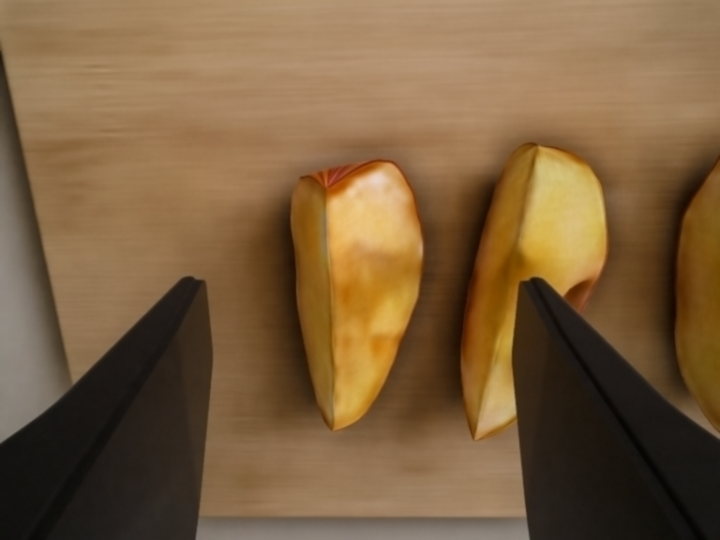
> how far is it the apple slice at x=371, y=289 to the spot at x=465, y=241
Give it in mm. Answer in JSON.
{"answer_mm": 24}
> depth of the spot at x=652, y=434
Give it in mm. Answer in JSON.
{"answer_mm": 54}
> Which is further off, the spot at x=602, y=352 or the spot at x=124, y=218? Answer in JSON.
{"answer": "spot at x=124, y=218"}
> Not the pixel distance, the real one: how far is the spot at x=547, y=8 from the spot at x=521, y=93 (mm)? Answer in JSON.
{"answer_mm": 16}
